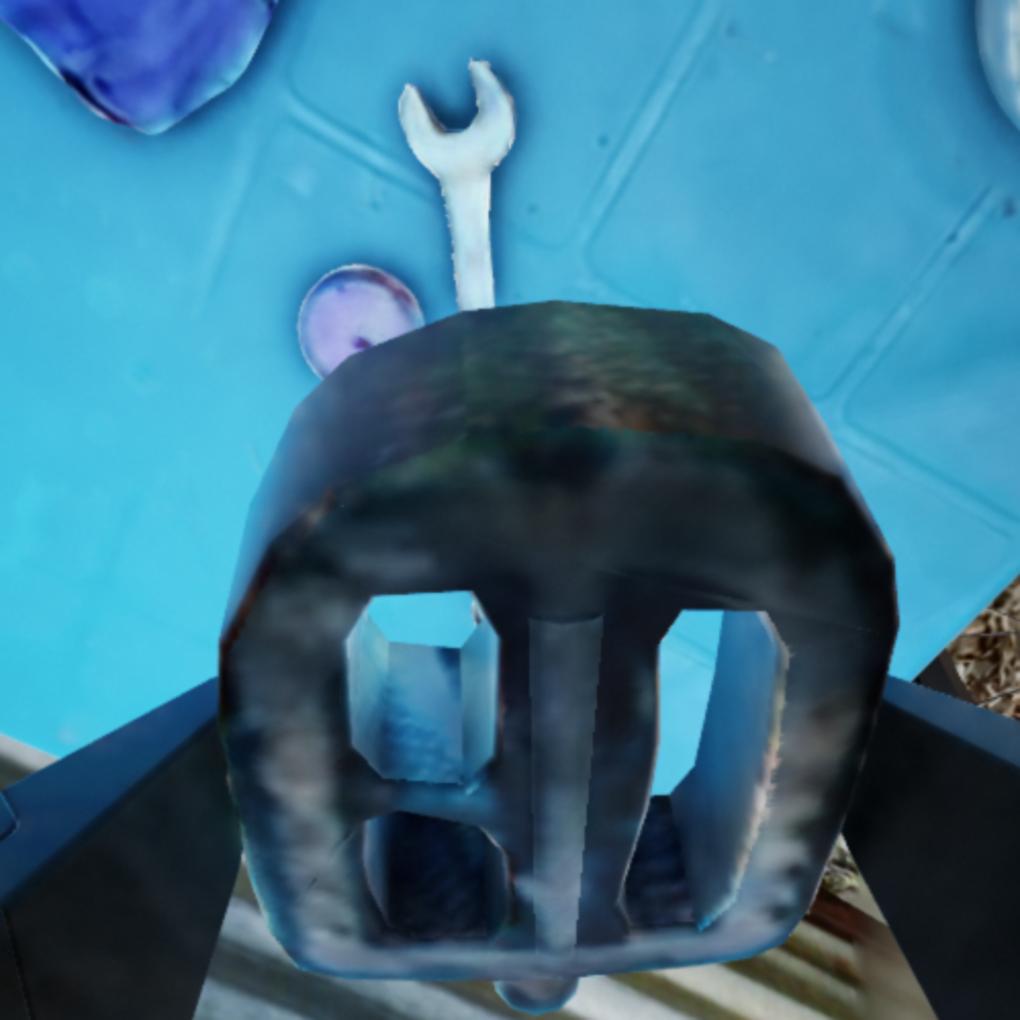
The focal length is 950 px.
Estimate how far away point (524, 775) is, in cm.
9.1
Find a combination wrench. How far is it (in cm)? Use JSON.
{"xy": [467, 150], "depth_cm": 26.1}
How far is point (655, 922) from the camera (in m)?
0.116
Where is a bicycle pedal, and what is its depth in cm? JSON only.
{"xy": [352, 820], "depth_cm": 9.6}
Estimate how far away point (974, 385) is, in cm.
29.1
